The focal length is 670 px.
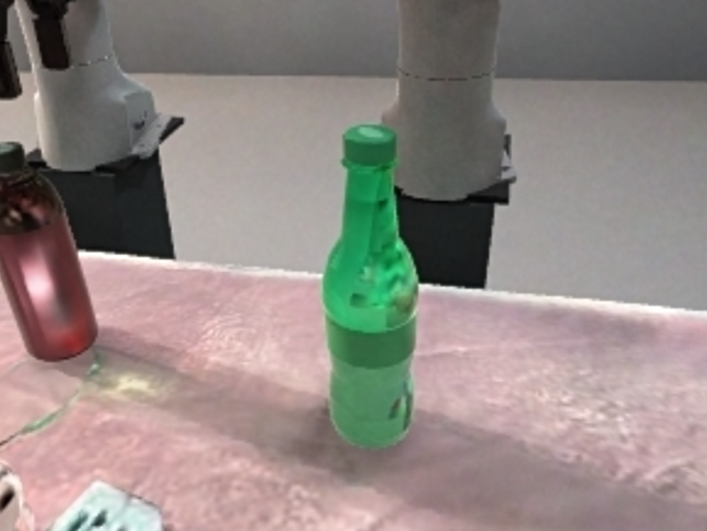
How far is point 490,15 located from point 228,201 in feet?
5.831

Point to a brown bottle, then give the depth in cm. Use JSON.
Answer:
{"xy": [45, 260], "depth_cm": 50.8}

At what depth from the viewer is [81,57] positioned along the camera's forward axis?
0.832 metres

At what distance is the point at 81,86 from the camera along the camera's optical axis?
33.43 inches

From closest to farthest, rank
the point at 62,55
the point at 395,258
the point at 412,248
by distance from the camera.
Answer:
the point at 395,258 < the point at 62,55 < the point at 412,248

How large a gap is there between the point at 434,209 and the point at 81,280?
0.430 meters

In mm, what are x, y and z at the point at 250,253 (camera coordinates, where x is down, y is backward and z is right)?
(-43, -2101, -329)

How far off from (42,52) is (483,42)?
46.0 cm

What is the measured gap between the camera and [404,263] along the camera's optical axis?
41.9cm

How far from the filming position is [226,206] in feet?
7.773

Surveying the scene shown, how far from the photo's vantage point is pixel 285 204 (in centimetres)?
238.4

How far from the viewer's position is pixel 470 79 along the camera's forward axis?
75.5 centimetres

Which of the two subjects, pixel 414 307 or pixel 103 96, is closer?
pixel 414 307

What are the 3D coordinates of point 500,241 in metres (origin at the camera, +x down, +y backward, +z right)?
(-0.082, -2.170, 0.448)

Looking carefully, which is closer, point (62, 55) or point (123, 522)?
point (123, 522)

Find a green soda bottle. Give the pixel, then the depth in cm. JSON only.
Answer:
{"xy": [360, 321], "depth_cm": 41.8}

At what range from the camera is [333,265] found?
0.419 meters

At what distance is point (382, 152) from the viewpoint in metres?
0.377

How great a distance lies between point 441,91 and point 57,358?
488 mm
